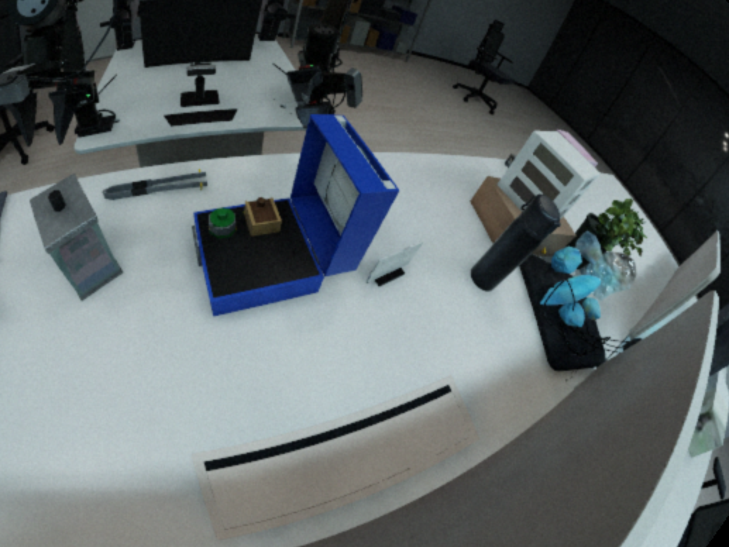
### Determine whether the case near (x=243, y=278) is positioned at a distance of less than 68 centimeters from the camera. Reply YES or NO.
YES

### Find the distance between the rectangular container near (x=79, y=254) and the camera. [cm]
It's 31.6 centimeters away.

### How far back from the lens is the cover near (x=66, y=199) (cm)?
About 30.1 centimeters.

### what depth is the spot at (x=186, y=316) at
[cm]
Close to 41.8 centimeters.

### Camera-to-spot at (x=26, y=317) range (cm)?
Close to 30.4 centimeters.

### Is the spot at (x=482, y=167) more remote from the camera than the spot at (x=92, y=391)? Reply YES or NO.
YES

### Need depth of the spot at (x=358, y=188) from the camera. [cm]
It's 35.1 centimeters away.

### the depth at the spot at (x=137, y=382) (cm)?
34.2 centimeters or so.

